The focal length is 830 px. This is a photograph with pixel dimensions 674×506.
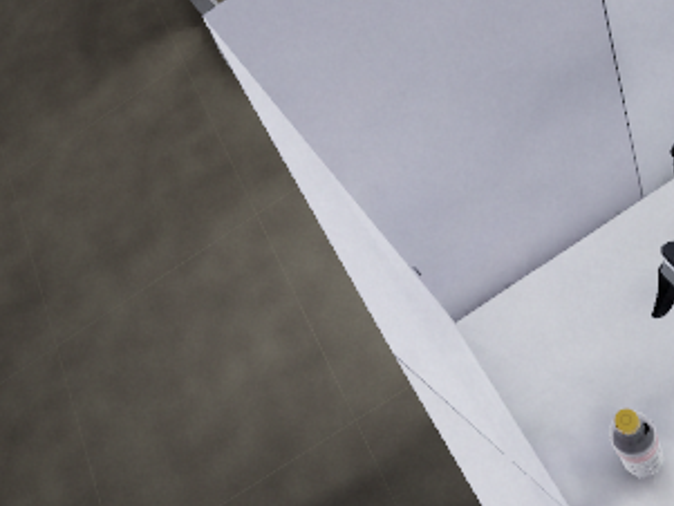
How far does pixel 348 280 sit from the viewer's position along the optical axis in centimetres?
247.4

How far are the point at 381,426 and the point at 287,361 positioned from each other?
1.209 ft

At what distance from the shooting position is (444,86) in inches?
39.75

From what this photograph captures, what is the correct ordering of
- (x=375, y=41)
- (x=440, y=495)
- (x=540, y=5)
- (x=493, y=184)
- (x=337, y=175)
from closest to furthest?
(x=375, y=41) < (x=540, y=5) < (x=337, y=175) < (x=493, y=184) < (x=440, y=495)

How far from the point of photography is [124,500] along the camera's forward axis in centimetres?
246.9

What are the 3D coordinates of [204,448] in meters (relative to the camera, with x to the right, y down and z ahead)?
(-0.379, 0.567, 2.431)

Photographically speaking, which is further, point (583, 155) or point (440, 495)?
point (440, 495)

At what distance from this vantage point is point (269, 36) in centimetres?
85.3

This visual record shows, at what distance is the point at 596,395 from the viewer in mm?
1290

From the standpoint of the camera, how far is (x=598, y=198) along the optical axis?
53.71 inches

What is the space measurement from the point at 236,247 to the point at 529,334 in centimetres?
147.8

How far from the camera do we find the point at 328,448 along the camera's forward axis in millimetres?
2270

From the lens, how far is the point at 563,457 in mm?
1270

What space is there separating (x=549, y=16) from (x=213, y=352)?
1.788 m

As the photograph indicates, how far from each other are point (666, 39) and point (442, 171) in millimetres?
371

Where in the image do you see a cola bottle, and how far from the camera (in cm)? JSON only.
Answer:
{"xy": [643, 455], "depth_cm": 107.5}

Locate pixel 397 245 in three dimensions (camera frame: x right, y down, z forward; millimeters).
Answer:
(89, -11, 1223)

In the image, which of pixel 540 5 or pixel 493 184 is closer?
pixel 540 5
